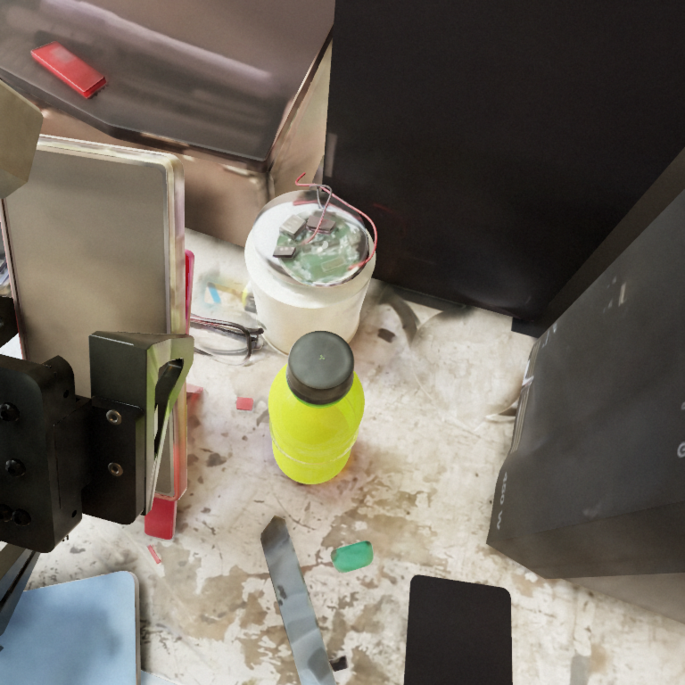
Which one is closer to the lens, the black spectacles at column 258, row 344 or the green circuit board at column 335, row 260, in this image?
green circuit board
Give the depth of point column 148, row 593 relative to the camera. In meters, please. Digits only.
0.329
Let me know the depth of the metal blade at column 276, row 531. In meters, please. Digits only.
0.350
